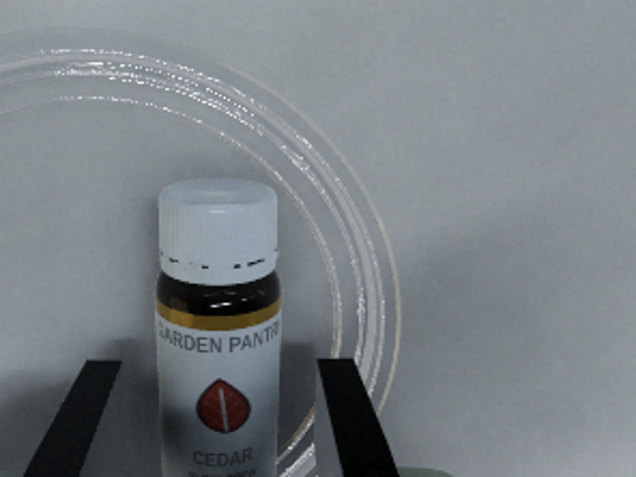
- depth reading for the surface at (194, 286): 3.8 inches.
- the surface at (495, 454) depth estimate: 6.0 inches.
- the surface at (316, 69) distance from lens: 4.4 inches.
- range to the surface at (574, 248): 5.3 inches.
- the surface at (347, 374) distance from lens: 4.2 inches.
